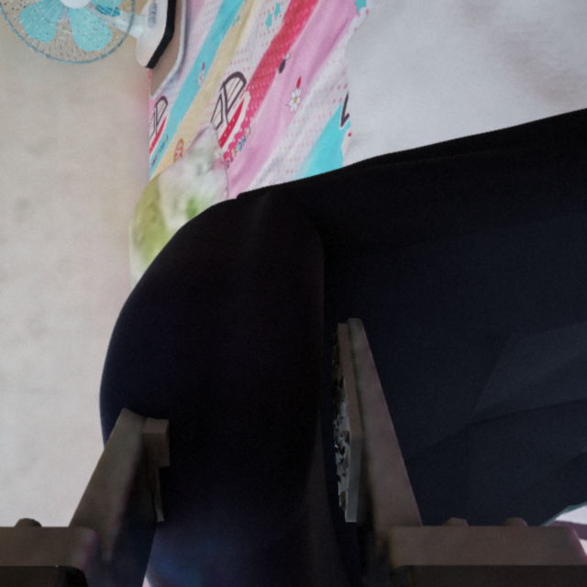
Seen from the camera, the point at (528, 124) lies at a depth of 19 centimetres.
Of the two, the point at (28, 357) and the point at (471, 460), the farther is the point at (28, 357).
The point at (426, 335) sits 19 centimetres from the camera.
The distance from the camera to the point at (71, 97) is 170 centimetres.
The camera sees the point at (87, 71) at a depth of 176 centimetres.
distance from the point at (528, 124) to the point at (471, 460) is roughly 14 centimetres
